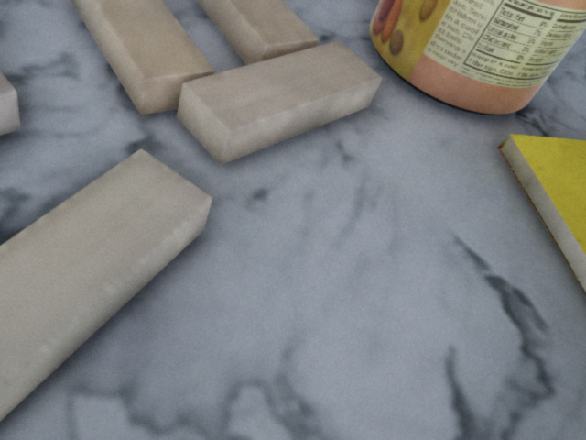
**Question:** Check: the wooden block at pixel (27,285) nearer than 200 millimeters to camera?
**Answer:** Yes

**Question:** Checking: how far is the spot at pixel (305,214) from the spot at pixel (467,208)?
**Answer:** 64 millimeters

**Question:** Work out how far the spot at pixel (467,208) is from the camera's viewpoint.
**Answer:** 202 millimeters

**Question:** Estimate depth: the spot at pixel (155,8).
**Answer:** 198 millimeters

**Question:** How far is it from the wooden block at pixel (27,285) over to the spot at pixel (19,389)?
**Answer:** 21 millimeters

